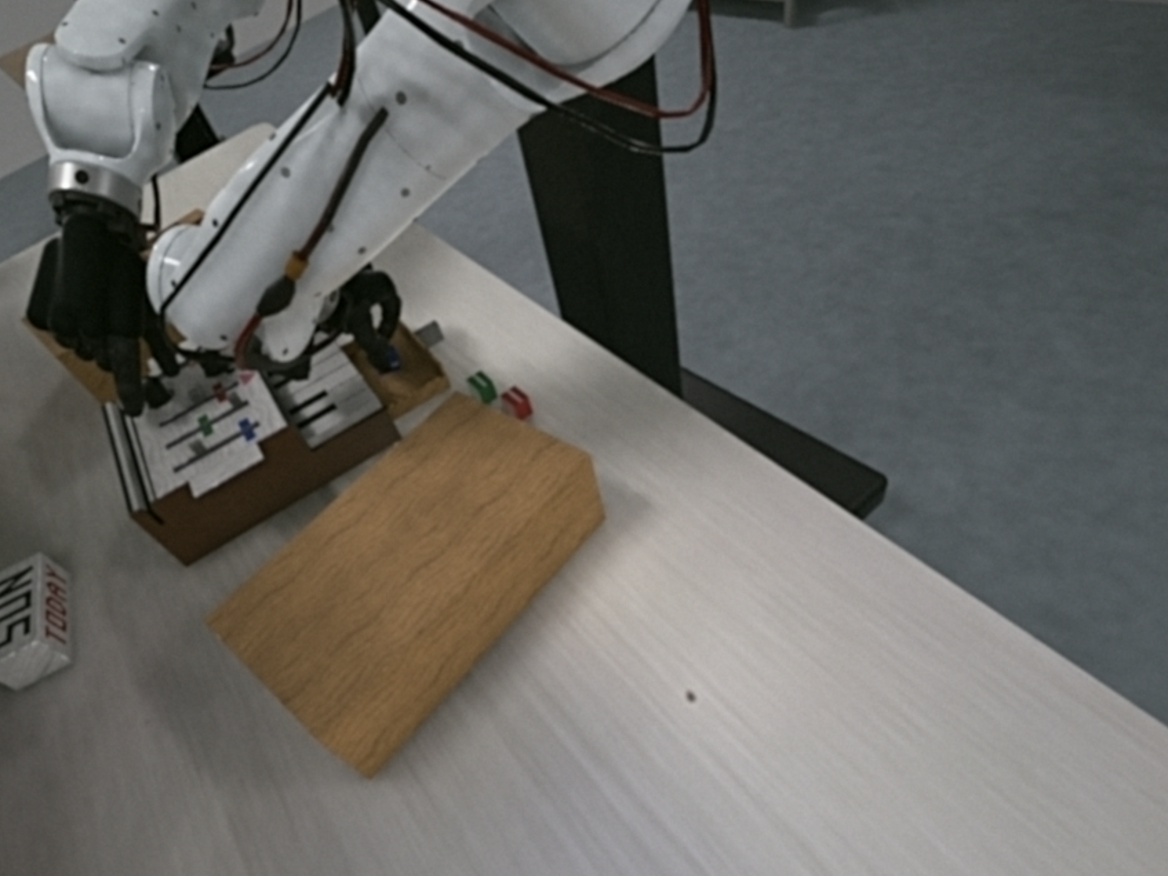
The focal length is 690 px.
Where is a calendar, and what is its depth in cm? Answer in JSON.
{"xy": [31, 644], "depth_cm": 58.4}
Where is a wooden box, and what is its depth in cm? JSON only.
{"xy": [424, 599], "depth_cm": 46.6}
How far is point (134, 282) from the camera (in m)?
0.595
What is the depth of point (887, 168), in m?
2.040
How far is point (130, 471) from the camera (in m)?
0.631
